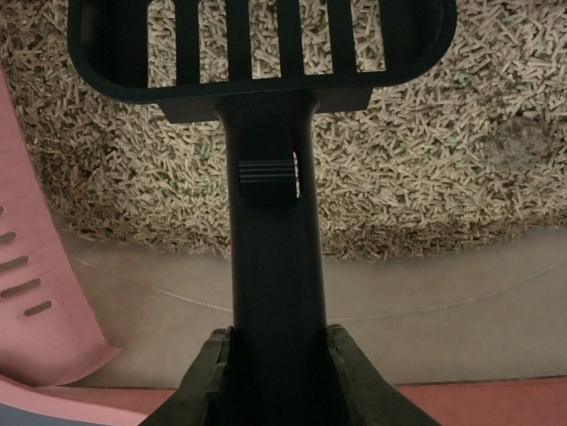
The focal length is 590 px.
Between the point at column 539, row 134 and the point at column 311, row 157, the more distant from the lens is the point at column 539, row 134.
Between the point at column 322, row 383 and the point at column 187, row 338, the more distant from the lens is the point at column 187, row 338.
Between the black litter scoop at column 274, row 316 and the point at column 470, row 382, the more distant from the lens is the point at column 470, row 382.
